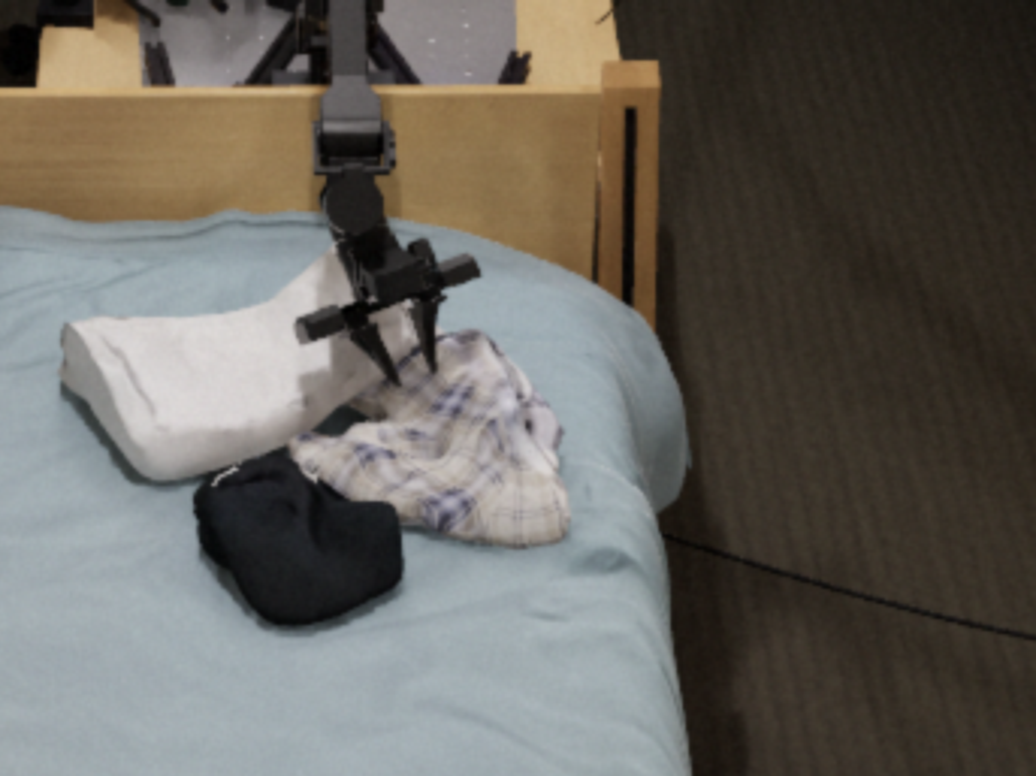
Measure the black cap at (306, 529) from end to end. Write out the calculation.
Actual size ≈ 15.0 cm
Opposite edges: (226, 570), (365, 501)
Size in pixels = √((365 - 226)² + (570 - 501)²) = 155 px
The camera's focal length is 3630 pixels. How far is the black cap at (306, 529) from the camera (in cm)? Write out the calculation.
Distance = focal length · actual size / size in pixels = 3630 · 15.0 / 155 = 351.3 cm
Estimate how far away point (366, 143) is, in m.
3.571
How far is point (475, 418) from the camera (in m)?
3.588
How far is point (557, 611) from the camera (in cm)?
345.2
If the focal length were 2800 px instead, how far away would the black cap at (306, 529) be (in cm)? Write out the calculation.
Distance = focal length · actual size / size in pixels = 2800 · 15.0 / 155 = 271.0 cm
